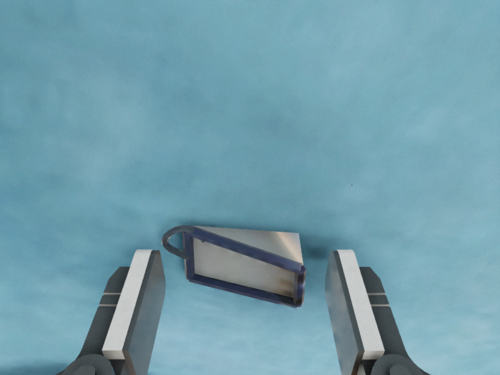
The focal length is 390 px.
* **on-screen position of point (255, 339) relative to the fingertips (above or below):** below
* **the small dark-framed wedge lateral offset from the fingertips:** 0.7 cm to the left
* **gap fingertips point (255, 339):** 5.9 cm
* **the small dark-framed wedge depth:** 13.8 cm
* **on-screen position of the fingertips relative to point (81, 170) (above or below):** below
